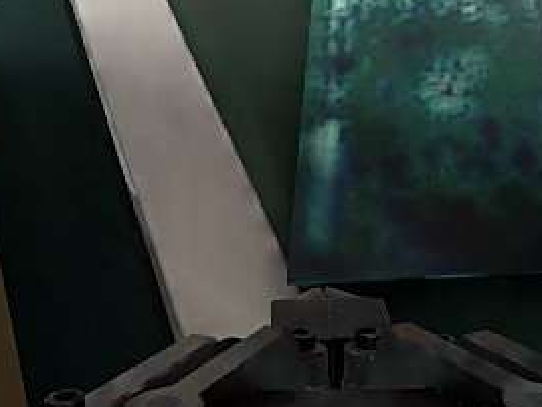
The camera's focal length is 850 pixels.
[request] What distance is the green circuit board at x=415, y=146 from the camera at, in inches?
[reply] The camera sees the green circuit board at x=415, y=146 at a depth of 11.0 in.
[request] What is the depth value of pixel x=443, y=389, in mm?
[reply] The distance between the lens and pixel x=443, y=389 is 138 mm.
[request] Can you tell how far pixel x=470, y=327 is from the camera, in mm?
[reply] The camera sees pixel x=470, y=327 at a depth of 255 mm.
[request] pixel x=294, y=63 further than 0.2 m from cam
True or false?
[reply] True.
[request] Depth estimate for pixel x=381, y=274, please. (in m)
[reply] The z-distance from the camera to pixel x=381, y=274 is 0.257 m.
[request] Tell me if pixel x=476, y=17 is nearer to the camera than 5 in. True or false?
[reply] False.
